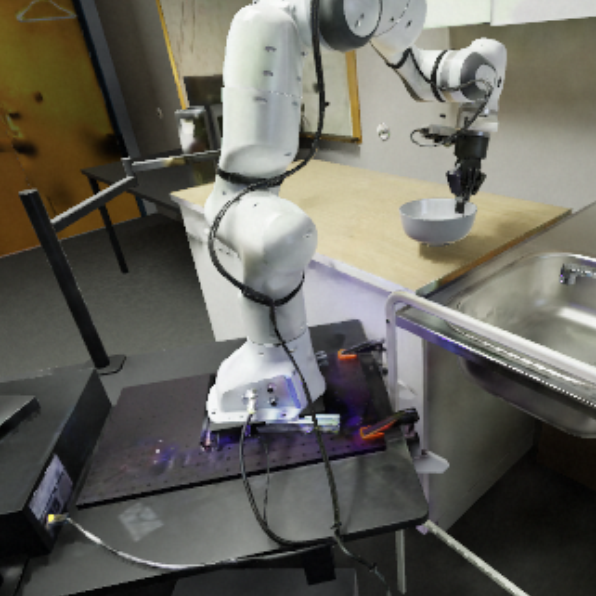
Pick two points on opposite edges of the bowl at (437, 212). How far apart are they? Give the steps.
Real size ~ 16.1 cm
Edges: (401, 222), (475, 222)
Apparent size = 475 - 401 = 74 px
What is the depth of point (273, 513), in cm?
73.8
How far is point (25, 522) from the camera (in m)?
0.67
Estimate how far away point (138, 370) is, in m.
1.10
